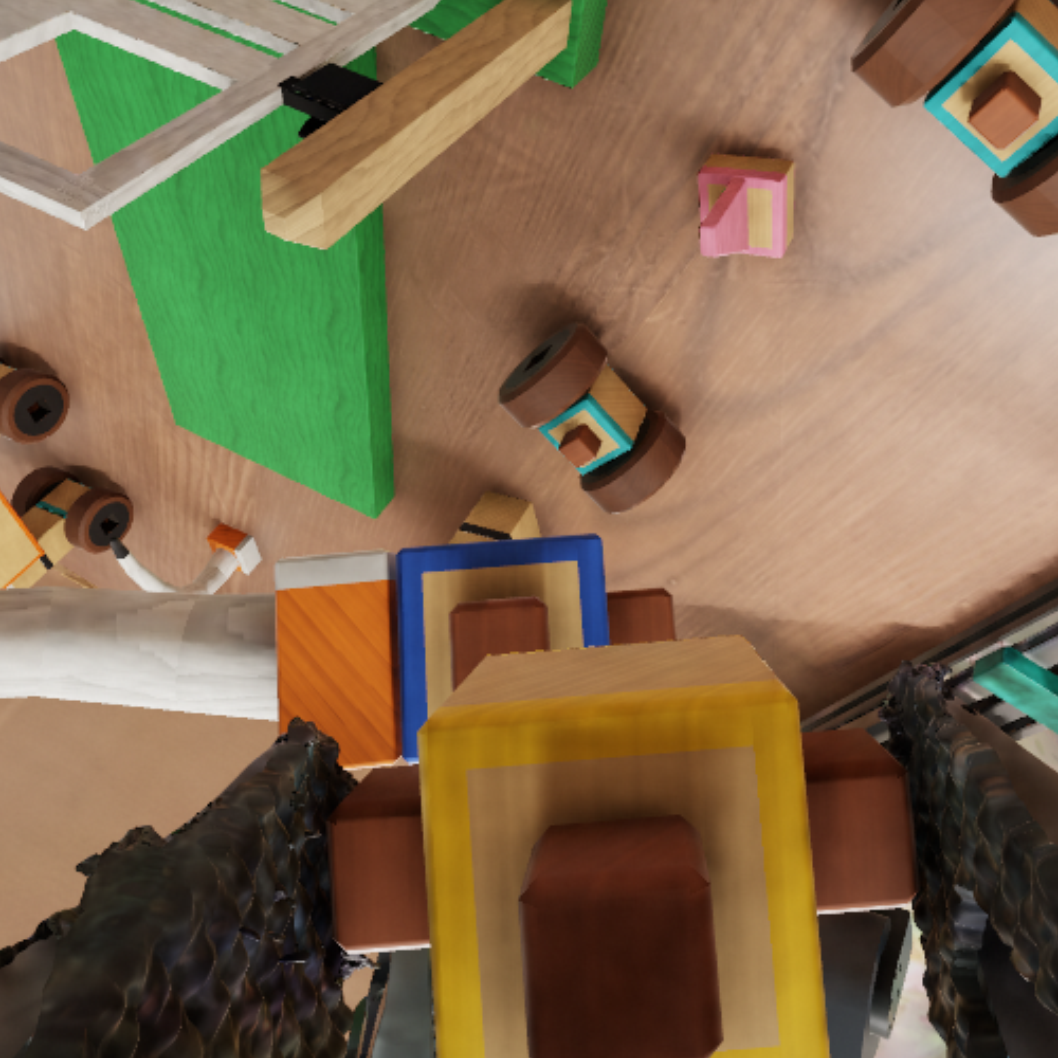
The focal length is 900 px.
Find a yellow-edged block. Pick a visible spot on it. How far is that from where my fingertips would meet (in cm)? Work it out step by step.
Where the fingertips would meet: at (624, 769), depth ~ 9.4 cm
Yellow-edged block: at (591, 957), depth ~ 6.1 cm
Forward = object depth - fingertip depth = 6.1 - 9.4 = -3.3 cm
Right of the fingertips ~ -0.2 cm
Down from the fingertips ~ 0.1 cm
Straight-line distance = sqrt(forward**2 + right**2 + down**2) = sqrt((-3.3)**2 + (-0.2)**2 + 0.1**2) = 3.3 cm
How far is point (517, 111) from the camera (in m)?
0.351
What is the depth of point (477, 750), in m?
0.073
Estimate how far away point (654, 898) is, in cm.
6.1
